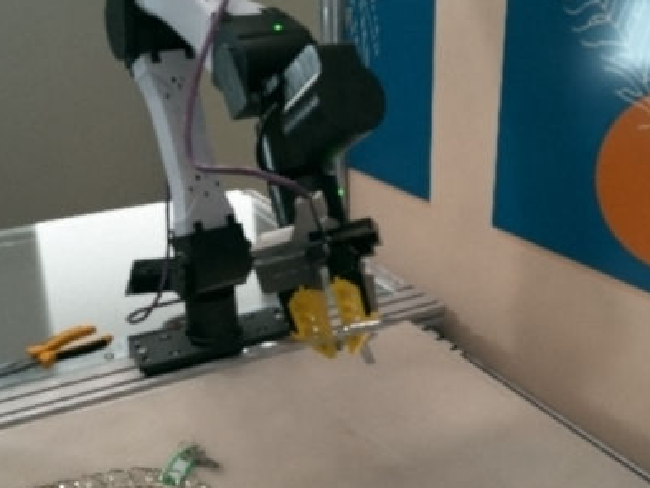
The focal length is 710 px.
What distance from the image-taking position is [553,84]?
28.76 inches

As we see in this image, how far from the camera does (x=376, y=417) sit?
28.11 inches

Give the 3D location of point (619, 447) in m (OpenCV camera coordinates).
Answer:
(0.307, 0.213, 0.733)

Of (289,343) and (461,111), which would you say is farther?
(461,111)

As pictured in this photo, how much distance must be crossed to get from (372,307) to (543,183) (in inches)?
12.14

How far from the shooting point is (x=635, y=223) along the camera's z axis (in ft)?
2.197

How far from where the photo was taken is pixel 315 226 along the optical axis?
1.601 ft

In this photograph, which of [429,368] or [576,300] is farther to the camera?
[429,368]

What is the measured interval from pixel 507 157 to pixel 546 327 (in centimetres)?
19.6

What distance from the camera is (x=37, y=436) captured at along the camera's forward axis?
699 millimetres

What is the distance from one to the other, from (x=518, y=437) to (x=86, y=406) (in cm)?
45.6

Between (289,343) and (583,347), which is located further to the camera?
(583,347)

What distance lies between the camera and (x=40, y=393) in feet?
2.543

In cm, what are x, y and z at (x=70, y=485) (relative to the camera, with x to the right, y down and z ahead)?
(-23.1, 21.9, 62.5)

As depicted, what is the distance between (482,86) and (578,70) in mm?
140

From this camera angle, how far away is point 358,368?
2.652 feet

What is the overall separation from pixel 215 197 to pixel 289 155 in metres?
0.240

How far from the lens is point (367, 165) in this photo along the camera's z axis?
42.63 inches

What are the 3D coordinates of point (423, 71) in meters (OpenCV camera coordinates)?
(0.123, -0.216, 0.918)

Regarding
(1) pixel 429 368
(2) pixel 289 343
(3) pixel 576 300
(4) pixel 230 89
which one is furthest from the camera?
(1) pixel 429 368

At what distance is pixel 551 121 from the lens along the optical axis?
0.741 m

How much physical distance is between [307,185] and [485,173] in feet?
1.146

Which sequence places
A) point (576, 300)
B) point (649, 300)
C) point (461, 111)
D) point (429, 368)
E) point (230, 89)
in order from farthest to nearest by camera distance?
point (461, 111) → point (429, 368) → point (576, 300) → point (649, 300) → point (230, 89)
